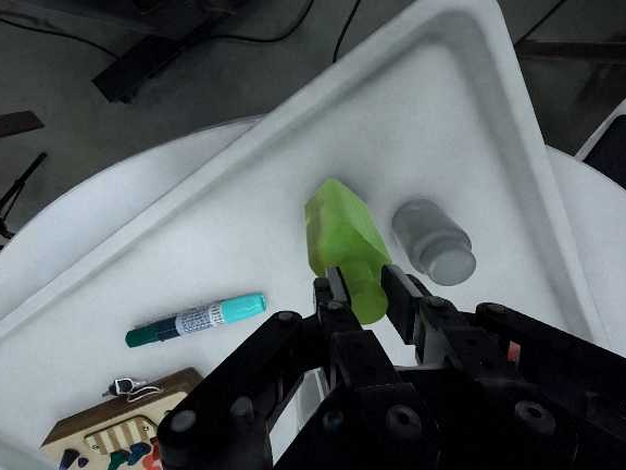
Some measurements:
Prompt: Which lies at a shorter distance from the camera: the spot at <144, 397> or the grey small bottle at <428, 245>?
A) the spot at <144, 397>
B) the grey small bottle at <428, 245>
Response: B

Prompt: Estimate how far from the lens the spot at <622, 456> is.
A) 7 centimetres
B) 5 centimetres
C) 3 centimetres
Response: A

Prompt: I'm trying to figure out if the spot at <443, 311> or the spot at <287, 247> is closer to the camera. Which?
A) the spot at <443, 311>
B) the spot at <287, 247>
Response: A

Prompt: Of the spot at <414, 404> and the spot at <248, 44>, which sits deeper in the scene?
A) the spot at <248, 44>
B) the spot at <414, 404>
Response: A

